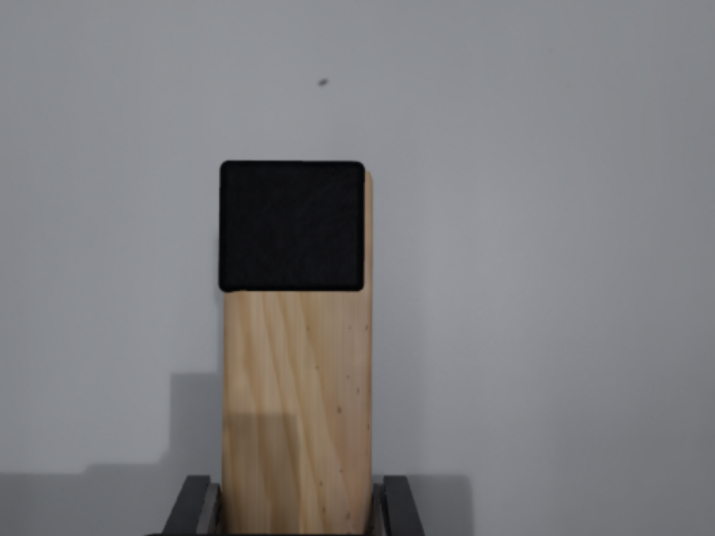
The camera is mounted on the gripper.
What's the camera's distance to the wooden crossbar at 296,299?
12.9 cm from the camera.
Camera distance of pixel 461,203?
About 24.1 cm.
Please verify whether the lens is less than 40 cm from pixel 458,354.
yep
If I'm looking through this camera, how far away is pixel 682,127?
That's 24.5 cm.
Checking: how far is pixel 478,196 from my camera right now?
Around 24.2 cm.
